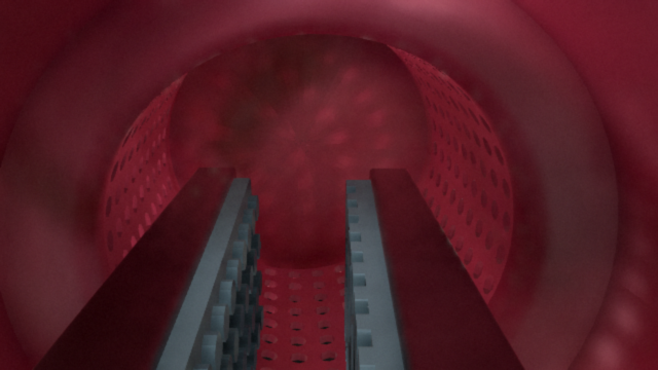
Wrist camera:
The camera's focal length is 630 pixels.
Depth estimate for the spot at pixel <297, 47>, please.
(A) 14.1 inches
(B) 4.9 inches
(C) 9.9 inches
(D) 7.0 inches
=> (B)
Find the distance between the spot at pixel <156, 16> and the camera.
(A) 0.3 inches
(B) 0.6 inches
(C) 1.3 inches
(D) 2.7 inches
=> (D)
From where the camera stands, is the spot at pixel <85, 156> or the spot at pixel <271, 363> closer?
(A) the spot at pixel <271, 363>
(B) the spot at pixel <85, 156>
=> (B)
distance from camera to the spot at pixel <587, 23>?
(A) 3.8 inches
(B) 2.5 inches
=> (B)
